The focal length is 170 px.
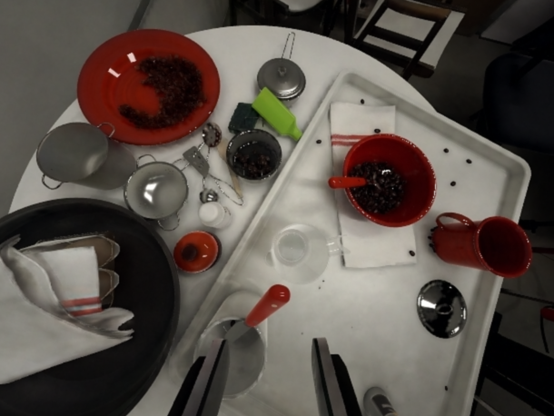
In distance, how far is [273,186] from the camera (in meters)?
0.30

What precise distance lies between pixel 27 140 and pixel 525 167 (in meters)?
1.08

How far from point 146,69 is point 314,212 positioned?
1.477ft

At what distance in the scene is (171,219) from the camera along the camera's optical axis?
315mm

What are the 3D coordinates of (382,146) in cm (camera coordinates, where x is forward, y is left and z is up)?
(31.0, -20.0, 11.6)

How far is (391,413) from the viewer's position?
0.24 m

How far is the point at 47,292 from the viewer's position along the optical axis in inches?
7.98

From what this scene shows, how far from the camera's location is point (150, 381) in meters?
0.22

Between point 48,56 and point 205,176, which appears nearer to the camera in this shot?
point 205,176

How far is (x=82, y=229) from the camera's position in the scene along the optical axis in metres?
0.30

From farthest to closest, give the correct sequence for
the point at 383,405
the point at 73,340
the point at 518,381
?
1. the point at 518,381
2. the point at 383,405
3. the point at 73,340

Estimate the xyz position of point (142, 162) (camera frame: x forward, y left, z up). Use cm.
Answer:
(32.9, 25.5, 8.8)

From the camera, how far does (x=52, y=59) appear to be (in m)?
0.40

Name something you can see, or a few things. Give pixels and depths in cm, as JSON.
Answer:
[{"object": "red handled spoon", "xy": [332, 184], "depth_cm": 23.7}, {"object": "orange lidded container", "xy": [195, 255], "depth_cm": 26.0}, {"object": "grey shaker", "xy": [373, 396], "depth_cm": 27.2}, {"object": "white cloth", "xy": [59, 310], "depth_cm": 20.9}, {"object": "red mug", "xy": [503, 242], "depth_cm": 27.7}, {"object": "grey metal container", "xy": [56, 160], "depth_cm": 27.5}]

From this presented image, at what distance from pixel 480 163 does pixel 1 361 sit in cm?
85.5

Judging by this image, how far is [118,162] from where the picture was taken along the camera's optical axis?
28.1 centimetres

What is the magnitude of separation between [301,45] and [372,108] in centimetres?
22.8

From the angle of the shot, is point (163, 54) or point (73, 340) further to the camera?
point (163, 54)
